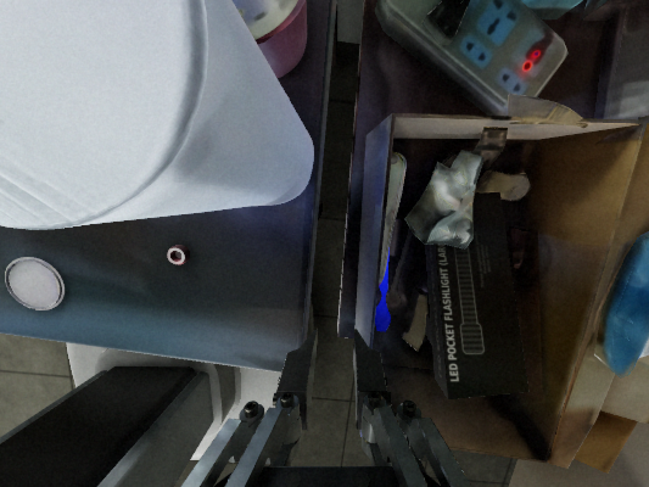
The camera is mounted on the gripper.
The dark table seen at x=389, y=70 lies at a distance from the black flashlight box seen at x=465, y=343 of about 12 inches.
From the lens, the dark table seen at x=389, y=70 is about 12 inches away.
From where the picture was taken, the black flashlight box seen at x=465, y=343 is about 10 inches away.
